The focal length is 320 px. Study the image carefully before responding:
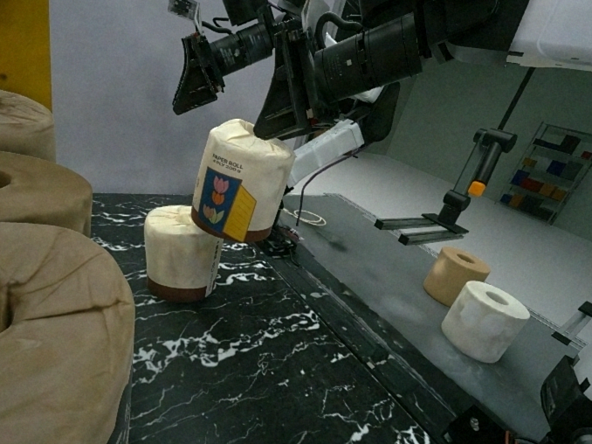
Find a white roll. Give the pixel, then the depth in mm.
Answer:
(483, 329), 544 mm

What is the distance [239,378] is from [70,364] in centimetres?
34.5

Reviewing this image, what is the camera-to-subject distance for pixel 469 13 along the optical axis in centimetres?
26.6

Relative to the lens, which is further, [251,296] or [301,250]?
[301,250]

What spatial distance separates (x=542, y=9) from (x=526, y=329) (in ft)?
2.262

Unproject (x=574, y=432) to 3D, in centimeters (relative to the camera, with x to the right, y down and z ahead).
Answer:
(25.3, 19.2, 29.3)

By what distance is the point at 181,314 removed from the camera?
0.454 m

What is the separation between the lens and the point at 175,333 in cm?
41.9

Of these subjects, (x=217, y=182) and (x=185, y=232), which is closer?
(x=217, y=182)

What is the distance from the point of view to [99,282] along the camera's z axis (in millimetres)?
104

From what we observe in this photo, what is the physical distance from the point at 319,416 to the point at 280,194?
10.58 inches

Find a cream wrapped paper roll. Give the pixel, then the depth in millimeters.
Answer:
(251,182), 356 millimeters

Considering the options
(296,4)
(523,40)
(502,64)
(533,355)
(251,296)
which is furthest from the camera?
(533,355)

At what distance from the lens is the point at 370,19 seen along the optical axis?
1.110 ft

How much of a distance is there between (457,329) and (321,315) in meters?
0.247

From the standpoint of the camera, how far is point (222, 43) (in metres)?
0.548

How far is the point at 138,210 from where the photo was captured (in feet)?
2.293

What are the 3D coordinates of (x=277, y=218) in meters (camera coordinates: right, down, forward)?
(-0.044, -0.008, 0.733)

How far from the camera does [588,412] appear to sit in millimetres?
287
